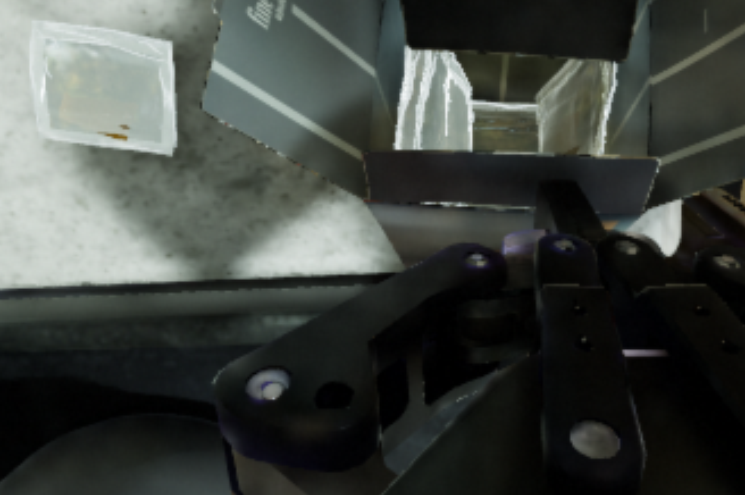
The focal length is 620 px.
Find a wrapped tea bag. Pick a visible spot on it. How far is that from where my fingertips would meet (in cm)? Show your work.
Where the fingertips would meet: pixel (556, 213), depth ≈ 17.1 cm
Wrapped tea bag: pixel (94, 66), depth ≈ 33.1 cm
Forward = object depth - fingertip depth = 33.1 - 17.1 = 16.0 cm
Right of the fingertips ≈ -22.0 cm
Down from the fingertips ≈ -8.2 cm
Distance = √(forward² + right² + down²) = √(16.0² + (-22.0)² + (-8.2)²) = 28.4 cm
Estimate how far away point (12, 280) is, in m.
0.376
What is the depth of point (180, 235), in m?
0.362
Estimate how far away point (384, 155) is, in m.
0.157
